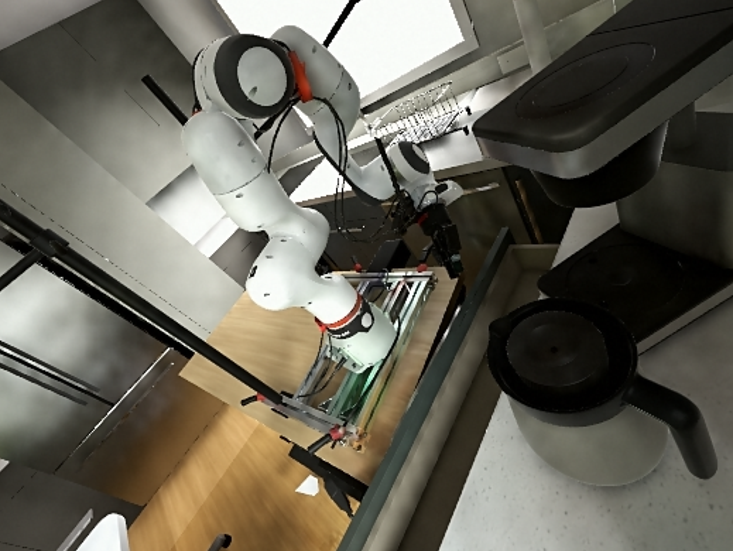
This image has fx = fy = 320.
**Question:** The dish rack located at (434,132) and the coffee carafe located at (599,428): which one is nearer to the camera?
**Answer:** coffee carafe

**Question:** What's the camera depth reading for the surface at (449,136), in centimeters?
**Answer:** 130.7

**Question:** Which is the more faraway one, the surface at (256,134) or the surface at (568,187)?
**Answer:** surface at (256,134)

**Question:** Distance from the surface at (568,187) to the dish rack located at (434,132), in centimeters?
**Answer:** 112.2

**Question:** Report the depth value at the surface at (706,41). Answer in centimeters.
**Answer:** 25.5

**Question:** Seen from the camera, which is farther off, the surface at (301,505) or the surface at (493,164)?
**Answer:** surface at (301,505)

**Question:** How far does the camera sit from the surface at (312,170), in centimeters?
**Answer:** 224.5

